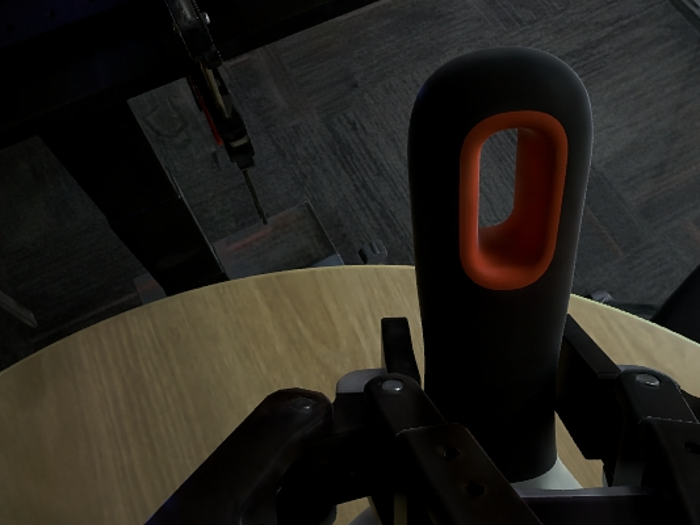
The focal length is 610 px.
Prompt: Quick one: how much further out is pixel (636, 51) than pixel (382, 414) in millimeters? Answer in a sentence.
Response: Pixel (636, 51) is farther by 1327 millimeters.

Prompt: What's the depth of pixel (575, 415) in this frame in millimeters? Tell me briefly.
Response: About 142 millimeters.

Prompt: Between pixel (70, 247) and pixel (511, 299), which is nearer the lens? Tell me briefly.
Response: Closer: pixel (511, 299)

